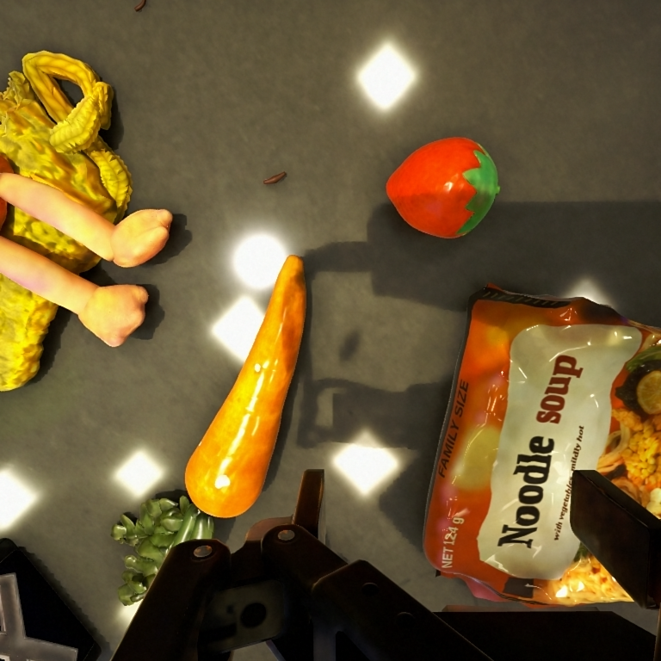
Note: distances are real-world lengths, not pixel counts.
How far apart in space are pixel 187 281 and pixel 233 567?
0.564ft

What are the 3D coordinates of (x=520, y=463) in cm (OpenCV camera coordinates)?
(9.0, 6.3, 20.9)

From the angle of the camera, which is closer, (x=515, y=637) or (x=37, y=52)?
(x=515, y=637)

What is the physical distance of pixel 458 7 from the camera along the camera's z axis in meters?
0.218

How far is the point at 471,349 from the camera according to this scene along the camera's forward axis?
21.1cm

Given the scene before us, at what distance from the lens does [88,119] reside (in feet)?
0.683

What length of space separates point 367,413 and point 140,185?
0.573 feet

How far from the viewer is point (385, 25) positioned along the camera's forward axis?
220mm

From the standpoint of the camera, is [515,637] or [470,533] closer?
[515,637]

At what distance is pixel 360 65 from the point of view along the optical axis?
0.731ft

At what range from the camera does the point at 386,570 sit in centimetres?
26.4

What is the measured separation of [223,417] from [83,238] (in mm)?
108

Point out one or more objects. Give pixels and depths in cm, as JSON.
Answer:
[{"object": "orange carrot", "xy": [227, 459], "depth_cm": 21.7}, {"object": "red strawberry", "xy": [451, 171], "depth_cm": 18.7}]

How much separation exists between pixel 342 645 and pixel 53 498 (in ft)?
0.826

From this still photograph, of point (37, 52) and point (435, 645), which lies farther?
point (37, 52)

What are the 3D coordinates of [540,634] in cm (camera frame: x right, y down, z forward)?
(3.7, 5.3, 7.7)

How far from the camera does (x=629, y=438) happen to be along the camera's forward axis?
8.20 inches

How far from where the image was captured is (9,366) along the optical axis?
22.7 cm
